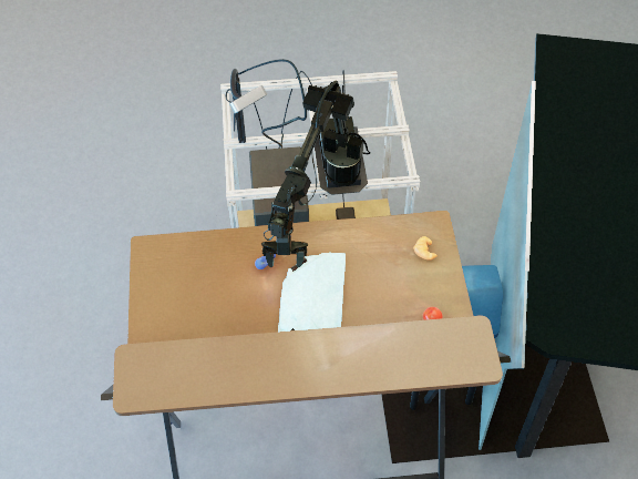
At what distance from the camera does the surface at x=627, y=431 appear in metres? Just the number. 2.73
How far does the surface at x=85, y=174 lie from the point of view of this shot in metres? Just the number. 3.35
What's the camera depth reading for the surface at x=145, y=162 in metres? Just the number. 3.38
Based on this photo, what's the distance between the surface at x=337, y=268 and the surface at x=541, y=114 in metres? Just the number. 0.72
Between the surface at x=295, y=438 and the surface at x=168, y=332, which is at greater depth? surface at x=295, y=438
How far from the surface at x=85, y=174 is the surface at x=145, y=162 in metres? Just the number. 0.22
